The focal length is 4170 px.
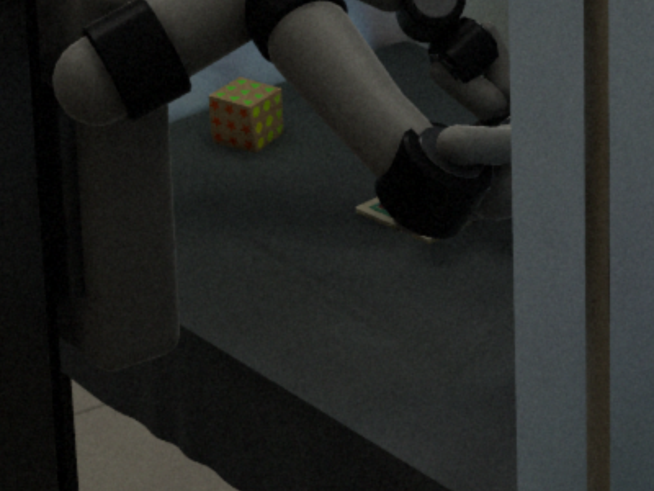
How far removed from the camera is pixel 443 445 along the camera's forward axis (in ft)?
12.895

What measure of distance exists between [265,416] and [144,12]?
21.78 inches

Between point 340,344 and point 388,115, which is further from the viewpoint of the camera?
point 340,344

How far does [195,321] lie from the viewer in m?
4.166

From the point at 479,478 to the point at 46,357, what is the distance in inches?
16.60

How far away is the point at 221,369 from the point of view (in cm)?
412.4

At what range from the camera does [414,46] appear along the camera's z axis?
473.3cm

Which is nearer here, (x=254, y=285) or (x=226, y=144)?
(x=254, y=285)

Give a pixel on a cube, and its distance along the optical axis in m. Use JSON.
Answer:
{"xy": [241, 112], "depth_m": 4.483}

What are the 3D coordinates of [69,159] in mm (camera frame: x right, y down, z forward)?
(-237, -79, 3830)

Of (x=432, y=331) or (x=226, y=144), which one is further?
(x=226, y=144)

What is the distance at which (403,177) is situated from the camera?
3589 millimetres

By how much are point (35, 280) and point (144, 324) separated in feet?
0.387

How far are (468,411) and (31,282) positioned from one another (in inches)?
17.43

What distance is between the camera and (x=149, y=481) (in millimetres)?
5348

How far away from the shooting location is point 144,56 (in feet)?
12.058

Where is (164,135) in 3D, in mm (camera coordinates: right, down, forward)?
(-150, -102, 3850)

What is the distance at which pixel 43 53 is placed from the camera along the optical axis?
12.637 feet
